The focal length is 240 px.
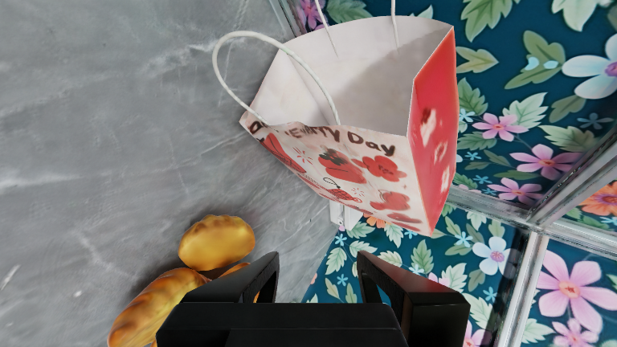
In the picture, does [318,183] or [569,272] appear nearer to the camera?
[318,183]

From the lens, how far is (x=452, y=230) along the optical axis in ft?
1.932

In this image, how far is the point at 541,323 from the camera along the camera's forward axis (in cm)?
46.0

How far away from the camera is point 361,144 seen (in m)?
0.213

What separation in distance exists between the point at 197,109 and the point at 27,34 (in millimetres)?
120

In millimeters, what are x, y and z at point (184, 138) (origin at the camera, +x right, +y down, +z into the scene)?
(-129, -36, 254)

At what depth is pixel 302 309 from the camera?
0.072 m

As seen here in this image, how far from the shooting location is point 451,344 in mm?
80

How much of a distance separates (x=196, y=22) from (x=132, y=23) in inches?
2.16

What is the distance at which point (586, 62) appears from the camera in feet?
0.864

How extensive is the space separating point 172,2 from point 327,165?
0.223 meters

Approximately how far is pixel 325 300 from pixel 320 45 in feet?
1.904

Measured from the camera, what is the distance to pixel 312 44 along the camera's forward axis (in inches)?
12.16

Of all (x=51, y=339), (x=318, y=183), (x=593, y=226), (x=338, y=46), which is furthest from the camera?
(x=593, y=226)

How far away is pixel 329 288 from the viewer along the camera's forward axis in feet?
2.073

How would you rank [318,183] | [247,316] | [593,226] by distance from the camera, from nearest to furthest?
[247,316] → [318,183] → [593,226]

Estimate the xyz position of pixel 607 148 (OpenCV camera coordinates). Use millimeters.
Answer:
(352, -30, 287)

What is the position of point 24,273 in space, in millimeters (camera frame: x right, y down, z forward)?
(-218, 77, 187)

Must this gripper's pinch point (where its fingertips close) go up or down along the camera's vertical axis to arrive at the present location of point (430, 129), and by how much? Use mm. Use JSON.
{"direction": "up", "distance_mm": 99}

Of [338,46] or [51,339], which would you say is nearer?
[51,339]

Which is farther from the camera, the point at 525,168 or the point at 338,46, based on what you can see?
the point at 525,168

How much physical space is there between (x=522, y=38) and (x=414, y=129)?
7.53 inches

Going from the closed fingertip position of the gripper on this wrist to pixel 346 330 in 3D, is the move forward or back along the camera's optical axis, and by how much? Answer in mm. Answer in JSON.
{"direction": "back", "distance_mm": 89}

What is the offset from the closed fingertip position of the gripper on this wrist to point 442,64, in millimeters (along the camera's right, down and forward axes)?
(113, -151, 61)

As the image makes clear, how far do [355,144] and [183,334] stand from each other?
0.599 ft

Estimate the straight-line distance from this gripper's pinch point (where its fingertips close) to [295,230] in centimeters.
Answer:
33.6

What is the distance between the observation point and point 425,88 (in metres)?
0.217
